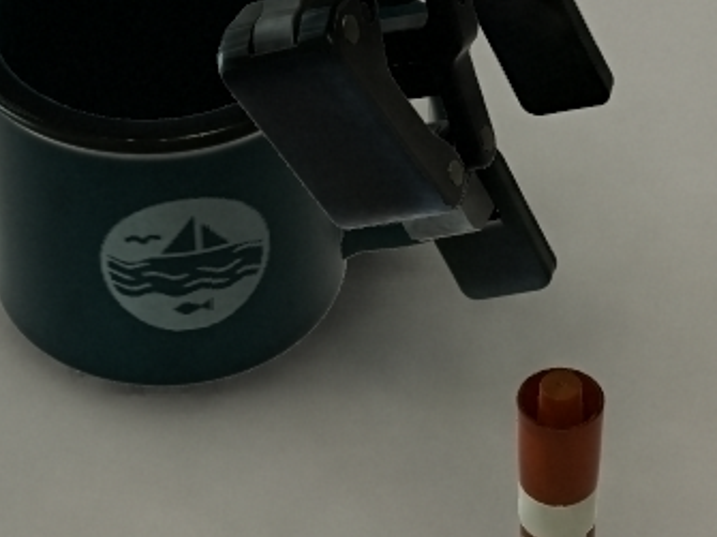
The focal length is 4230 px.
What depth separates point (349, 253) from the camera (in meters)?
1.128

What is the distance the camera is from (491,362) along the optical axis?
111.7 cm

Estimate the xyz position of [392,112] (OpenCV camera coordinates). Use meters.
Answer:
(0.007, -0.031, 0.839)

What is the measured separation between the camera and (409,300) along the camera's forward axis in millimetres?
1134

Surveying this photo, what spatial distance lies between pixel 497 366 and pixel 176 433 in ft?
0.286

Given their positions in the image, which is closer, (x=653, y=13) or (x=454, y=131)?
(x=454, y=131)

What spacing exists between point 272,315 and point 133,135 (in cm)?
8.3

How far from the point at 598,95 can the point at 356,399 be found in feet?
0.618

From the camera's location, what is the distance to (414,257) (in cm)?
114.6

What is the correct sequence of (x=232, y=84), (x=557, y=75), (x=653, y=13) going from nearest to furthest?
(x=232, y=84)
(x=557, y=75)
(x=653, y=13)

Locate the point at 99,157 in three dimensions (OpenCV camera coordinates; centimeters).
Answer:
(-6.4, -2.8, 105.4)

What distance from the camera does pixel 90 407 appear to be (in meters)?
1.108

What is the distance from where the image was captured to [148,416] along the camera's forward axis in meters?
1.105

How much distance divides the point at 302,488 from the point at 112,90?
13.4 cm

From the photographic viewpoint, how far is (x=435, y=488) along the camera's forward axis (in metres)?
1.085

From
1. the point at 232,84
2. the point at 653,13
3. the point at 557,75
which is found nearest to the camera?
the point at 232,84

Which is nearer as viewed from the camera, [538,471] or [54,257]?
[538,471]

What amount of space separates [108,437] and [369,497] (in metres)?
0.071

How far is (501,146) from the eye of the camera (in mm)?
1177

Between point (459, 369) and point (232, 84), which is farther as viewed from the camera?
point (459, 369)

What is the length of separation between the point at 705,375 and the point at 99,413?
15.9 cm

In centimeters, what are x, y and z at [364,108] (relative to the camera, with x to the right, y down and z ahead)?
(0.1, -3.2, 83.3)

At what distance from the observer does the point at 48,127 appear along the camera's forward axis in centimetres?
104.7
